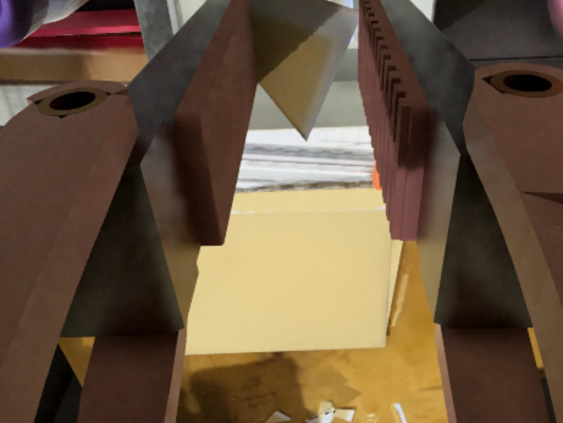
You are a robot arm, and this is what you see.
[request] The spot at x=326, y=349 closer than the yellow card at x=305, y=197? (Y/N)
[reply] N
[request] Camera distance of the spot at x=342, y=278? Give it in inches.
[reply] 14.5 in
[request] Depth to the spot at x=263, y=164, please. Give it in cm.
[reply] 31.4 cm
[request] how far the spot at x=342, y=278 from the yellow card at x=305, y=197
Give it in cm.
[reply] 8.2 cm
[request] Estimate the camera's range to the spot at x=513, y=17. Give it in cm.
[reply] 10.4 cm
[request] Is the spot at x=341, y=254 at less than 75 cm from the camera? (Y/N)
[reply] Y
